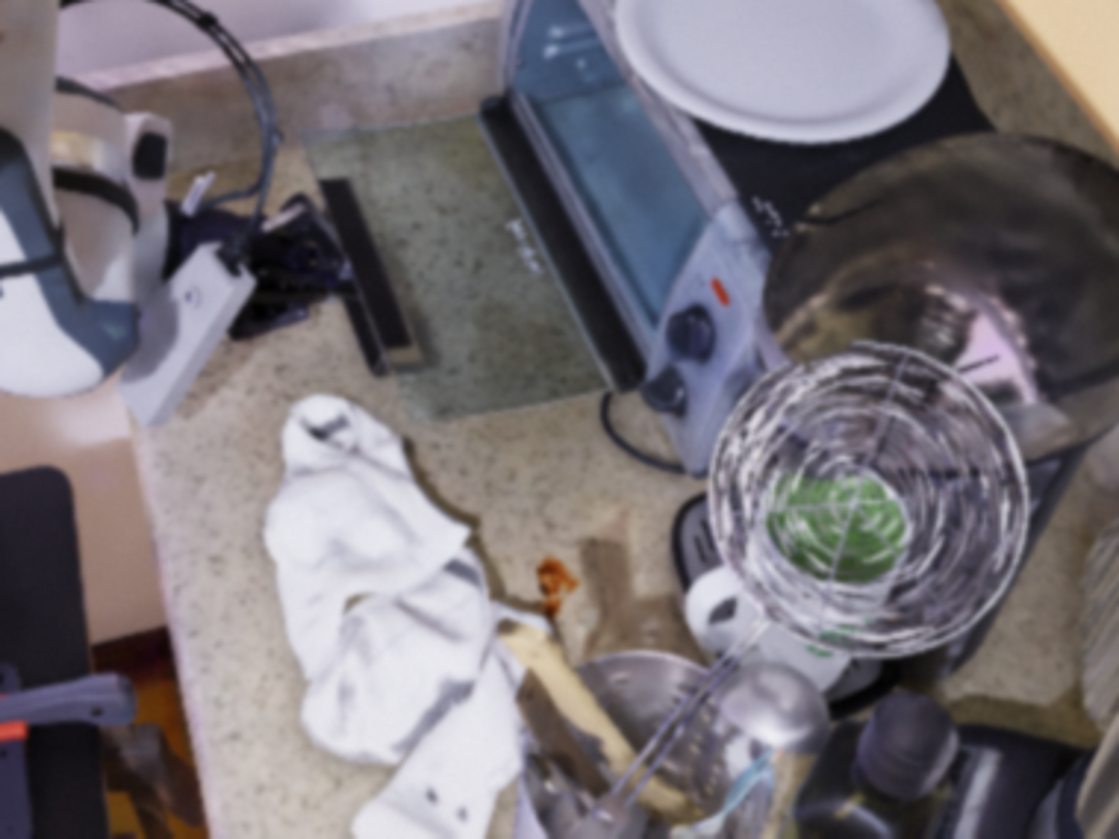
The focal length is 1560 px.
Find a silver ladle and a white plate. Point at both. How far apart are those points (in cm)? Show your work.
Silver ladle: at (761, 693), depth ≈ 74.0 cm
White plate: at (855, 33), depth ≈ 104.7 cm
Offset in the image plane ≈ 37.2 cm
Depth offset = 104.7 − 74.0 = 30.7 cm
Total distance = √(offset in the image plane² + depth offset²) = √(37.2² + 30.7²) = 48.2 cm
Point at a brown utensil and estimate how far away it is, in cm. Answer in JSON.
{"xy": [584, 772], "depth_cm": 81.6}
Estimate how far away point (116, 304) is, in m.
0.84
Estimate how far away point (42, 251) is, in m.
0.75
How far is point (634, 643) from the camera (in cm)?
98.5
